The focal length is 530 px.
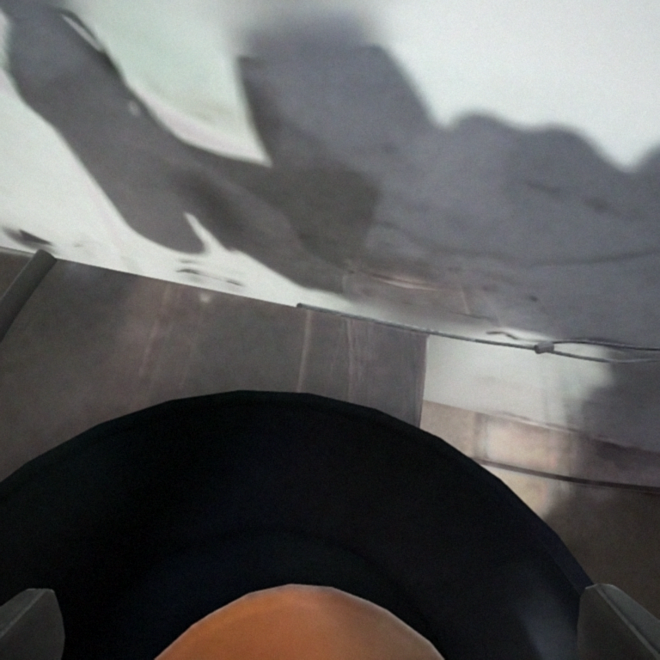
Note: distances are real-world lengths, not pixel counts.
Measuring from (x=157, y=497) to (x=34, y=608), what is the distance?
66 millimetres

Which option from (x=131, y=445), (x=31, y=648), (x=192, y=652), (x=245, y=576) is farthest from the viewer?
(x=245, y=576)

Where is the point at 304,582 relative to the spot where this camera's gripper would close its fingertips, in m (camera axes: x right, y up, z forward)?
(-0.006, -0.029, 0.070)

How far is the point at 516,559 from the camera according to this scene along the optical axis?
138 mm

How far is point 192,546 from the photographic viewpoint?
0.543ft

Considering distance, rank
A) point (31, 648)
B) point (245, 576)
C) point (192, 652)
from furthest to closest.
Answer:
1. point (245, 576)
2. point (192, 652)
3. point (31, 648)

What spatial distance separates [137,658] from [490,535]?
0.107 meters

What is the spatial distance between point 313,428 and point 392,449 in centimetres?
2.2

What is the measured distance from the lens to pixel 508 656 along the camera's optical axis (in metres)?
0.144

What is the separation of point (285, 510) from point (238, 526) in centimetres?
1.6

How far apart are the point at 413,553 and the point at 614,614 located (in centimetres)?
8.0

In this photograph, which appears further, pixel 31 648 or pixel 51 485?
pixel 51 485

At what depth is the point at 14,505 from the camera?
5.13 inches

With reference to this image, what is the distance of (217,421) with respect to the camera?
14.3cm

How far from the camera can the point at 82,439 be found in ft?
0.446

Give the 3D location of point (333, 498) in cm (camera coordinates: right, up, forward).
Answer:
(0.1, -5.1, 15.8)

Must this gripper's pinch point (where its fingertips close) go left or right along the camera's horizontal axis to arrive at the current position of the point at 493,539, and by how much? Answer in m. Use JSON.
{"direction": "right", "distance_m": 0.045}

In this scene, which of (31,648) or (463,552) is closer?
(31,648)

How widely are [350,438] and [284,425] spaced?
1.9cm

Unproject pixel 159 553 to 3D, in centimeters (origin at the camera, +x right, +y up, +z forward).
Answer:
(-5.2, -6.8, 16.1)

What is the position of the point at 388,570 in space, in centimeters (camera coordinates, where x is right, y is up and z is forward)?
(1.8, -7.5, 16.4)

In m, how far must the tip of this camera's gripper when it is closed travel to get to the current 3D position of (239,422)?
0.061

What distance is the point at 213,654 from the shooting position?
117mm

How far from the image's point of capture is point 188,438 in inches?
5.68

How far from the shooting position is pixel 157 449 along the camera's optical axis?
0.143m

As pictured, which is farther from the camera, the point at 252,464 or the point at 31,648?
the point at 252,464

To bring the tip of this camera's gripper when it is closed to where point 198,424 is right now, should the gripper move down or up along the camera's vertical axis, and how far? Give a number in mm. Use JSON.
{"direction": "up", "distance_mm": 24}
